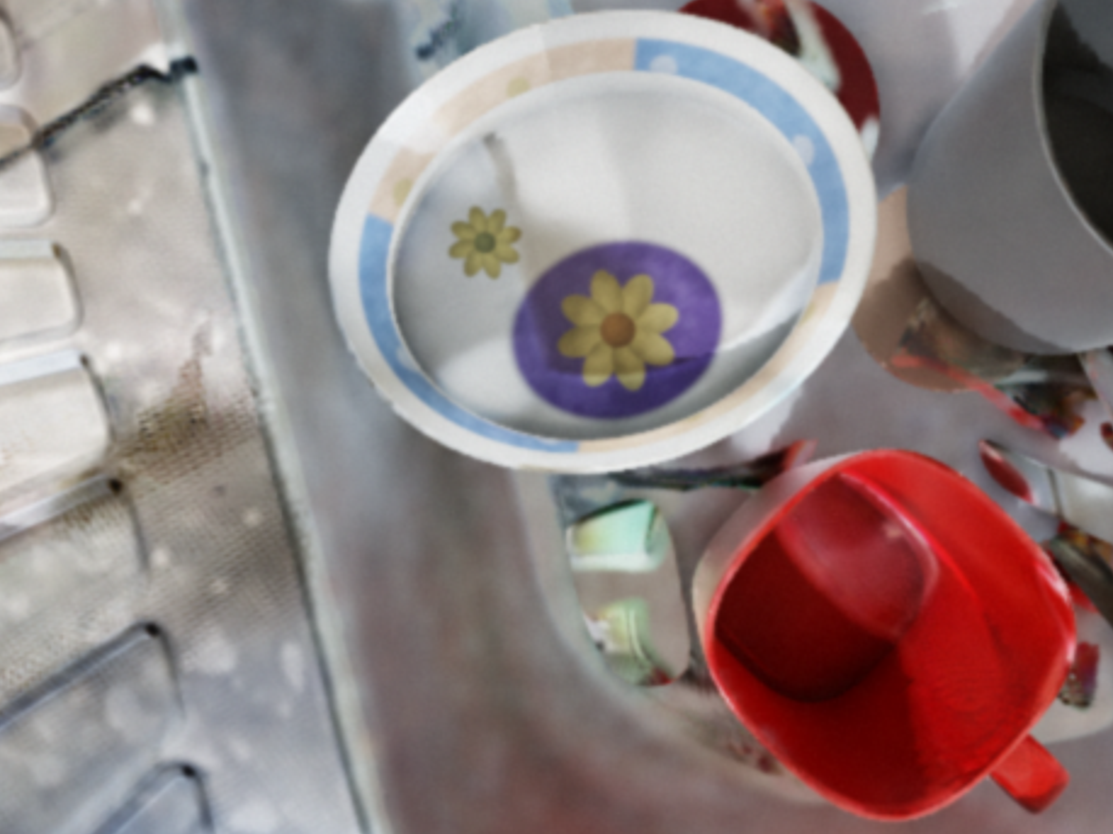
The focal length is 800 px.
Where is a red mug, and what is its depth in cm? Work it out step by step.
Pixel: (914, 691)
Endpoints: (702, 644), (1076, 625)
Size in the image = sqrt((1076 - 702)^2 + (644 - 625)^2) = 374 px
Real size: about 11.5 cm
Distance = focal length * real size / size in the image = 800 * 11.5 / 374 = 24.6 cm
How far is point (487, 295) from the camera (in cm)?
24.1
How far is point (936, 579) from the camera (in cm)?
28.9
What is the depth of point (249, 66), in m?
0.192
